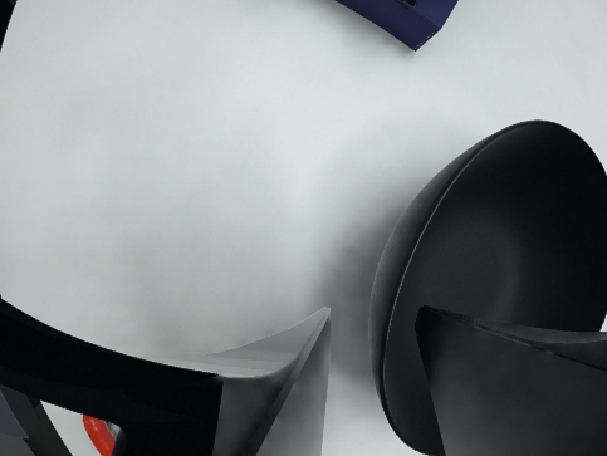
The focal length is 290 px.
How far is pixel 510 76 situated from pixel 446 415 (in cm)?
22.8

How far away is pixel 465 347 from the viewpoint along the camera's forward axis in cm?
5.8

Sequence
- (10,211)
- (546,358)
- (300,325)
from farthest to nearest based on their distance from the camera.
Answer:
(10,211) > (300,325) > (546,358)

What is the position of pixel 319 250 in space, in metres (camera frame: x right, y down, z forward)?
(0.008, 0.012, 0.149)

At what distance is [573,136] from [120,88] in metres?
0.230

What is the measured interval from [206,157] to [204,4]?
0.096m

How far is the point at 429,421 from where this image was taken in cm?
11.8

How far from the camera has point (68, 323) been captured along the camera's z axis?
0.131m

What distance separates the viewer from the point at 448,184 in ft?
0.264

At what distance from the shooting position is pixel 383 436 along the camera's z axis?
6.45 inches

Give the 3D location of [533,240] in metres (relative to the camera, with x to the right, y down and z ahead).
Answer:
(0.151, 0.007, 0.151)

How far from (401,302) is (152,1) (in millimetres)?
232

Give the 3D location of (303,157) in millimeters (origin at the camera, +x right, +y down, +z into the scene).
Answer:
(0, -36, 145)

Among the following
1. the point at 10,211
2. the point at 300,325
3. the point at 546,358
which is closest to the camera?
the point at 546,358

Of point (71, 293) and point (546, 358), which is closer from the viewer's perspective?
point (546, 358)

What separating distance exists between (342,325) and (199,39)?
7.04 inches

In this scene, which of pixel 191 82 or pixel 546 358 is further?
pixel 191 82

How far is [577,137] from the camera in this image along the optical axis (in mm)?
87

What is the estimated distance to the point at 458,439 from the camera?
0.178ft

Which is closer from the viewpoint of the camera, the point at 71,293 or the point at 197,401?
the point at 197,401

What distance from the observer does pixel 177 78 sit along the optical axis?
0.436ft

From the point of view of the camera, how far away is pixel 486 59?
15.7 centimetres

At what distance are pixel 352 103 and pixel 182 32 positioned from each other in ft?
0.348
